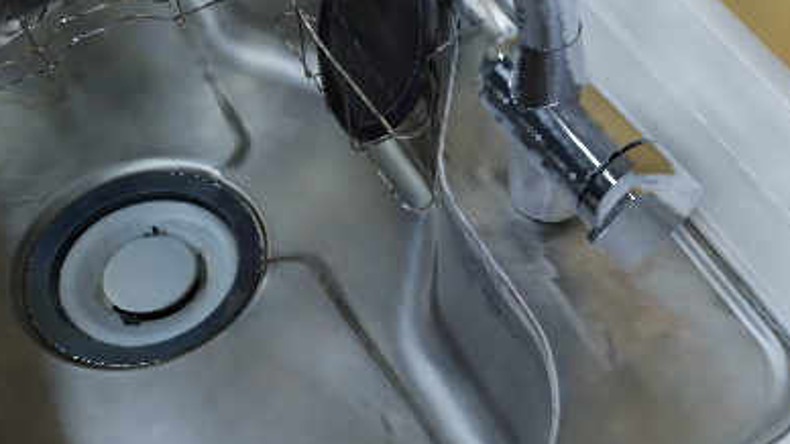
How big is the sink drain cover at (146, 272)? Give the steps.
Real span ≈ 14.3 cm
Endpoints: (59, 295), (238, 250)
Span in the image = √((238 − 59)² + (295 − 250)²) = 185 px
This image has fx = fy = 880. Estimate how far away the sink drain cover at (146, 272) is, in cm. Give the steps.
Depth = focal length × real span ÷ span in the image = 880 × 14.3 ÷ 185 = 68.0 cm
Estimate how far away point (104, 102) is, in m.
0.778
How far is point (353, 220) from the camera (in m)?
0.724
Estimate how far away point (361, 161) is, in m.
0.751
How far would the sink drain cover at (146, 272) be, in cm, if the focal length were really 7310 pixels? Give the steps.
Depth = focal length × real span ÷ span in the image = 7310 × 14.3 ÷ 185 = 565.0 cm
